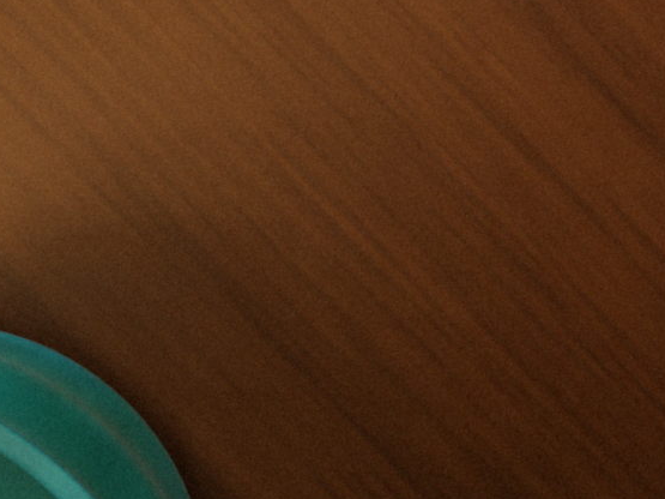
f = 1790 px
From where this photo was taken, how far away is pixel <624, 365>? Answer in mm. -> 161mm
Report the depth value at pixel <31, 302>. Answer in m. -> 0.16m
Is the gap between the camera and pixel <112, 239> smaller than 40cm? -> yes
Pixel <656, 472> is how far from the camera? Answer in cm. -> 16cm
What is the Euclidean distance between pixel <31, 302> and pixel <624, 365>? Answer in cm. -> 5cm
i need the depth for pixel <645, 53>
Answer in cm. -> 16cm
